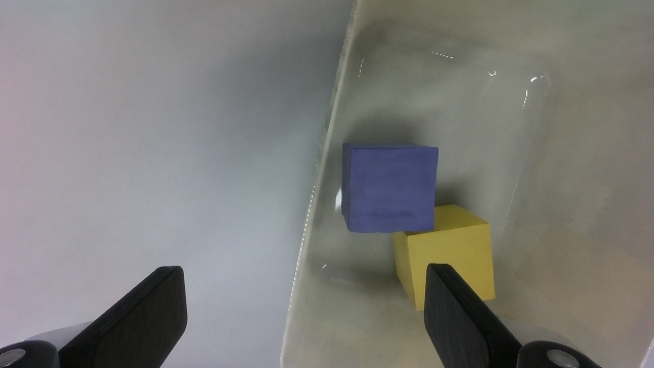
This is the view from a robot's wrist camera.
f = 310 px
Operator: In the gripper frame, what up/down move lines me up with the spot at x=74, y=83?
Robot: up 3.4 inches
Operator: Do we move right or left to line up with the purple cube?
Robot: right
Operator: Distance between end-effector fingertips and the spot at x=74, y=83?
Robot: 11.1 inches
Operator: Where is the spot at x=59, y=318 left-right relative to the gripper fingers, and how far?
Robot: left 9.7 inches
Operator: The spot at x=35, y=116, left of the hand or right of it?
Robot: left
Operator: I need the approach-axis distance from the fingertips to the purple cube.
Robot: 4.6 inches
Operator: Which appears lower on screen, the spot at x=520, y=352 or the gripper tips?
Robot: the spot at x=520, y=352
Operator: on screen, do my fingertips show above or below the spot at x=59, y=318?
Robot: above
